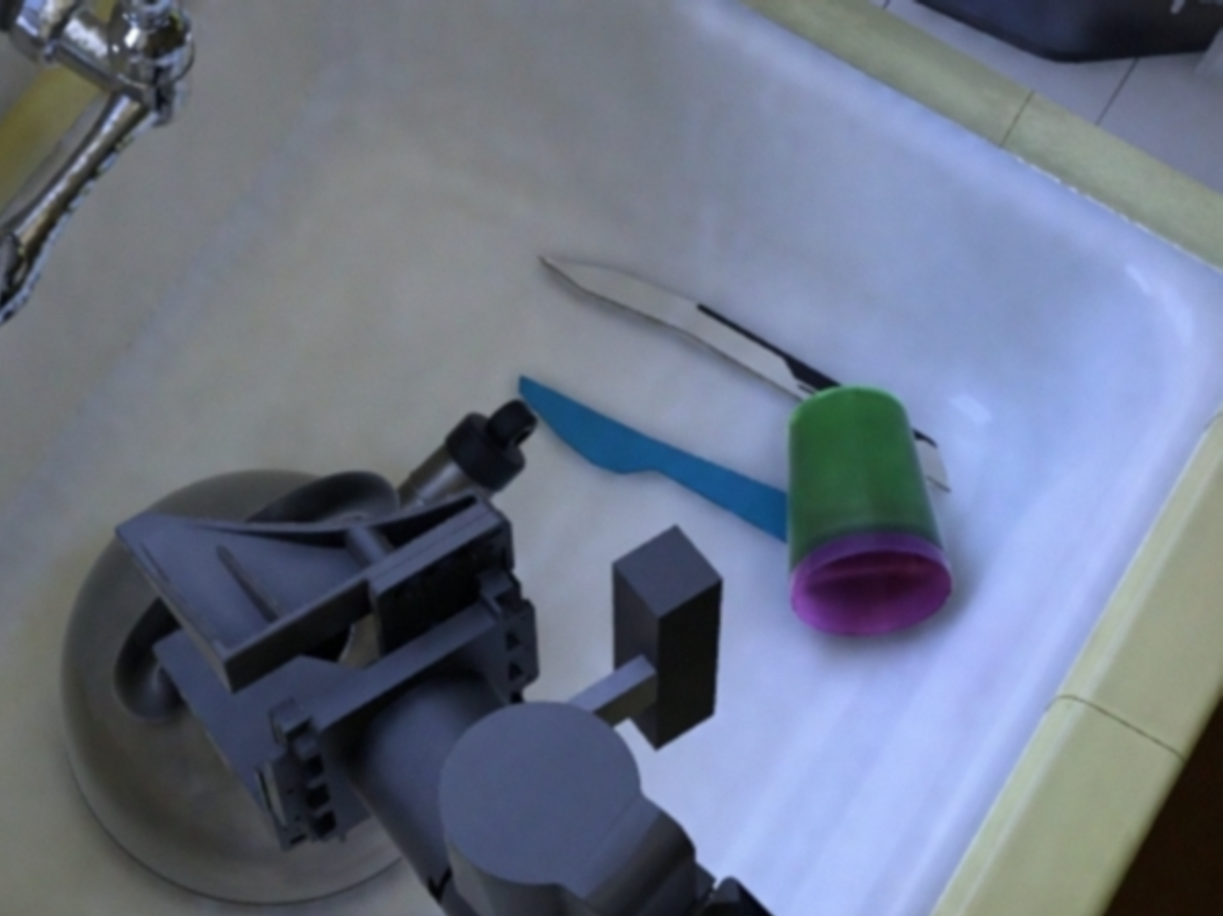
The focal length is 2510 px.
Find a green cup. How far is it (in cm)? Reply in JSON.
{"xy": [843, 583], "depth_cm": 120.8}
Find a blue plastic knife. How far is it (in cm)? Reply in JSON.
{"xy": [571, 423], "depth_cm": 123.8}
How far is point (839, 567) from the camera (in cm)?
121.2
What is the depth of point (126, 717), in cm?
106.5
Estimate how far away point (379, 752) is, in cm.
79.3
